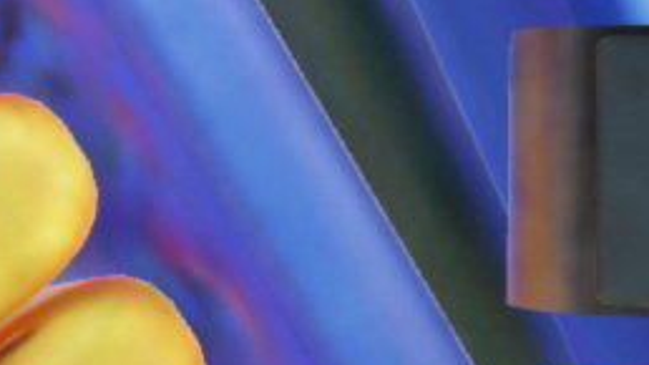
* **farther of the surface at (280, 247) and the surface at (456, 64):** The surface at (456, 64).
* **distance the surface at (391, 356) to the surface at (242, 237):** 2.2 centimeters.
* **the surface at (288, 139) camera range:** 17.1 centimeters.
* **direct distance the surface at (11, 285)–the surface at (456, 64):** 13.4 centimeters.
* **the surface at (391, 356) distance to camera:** 17.5 centimeters.
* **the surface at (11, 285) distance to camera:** 15.8 centimeters.
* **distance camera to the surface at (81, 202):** 16.4 centimeters.
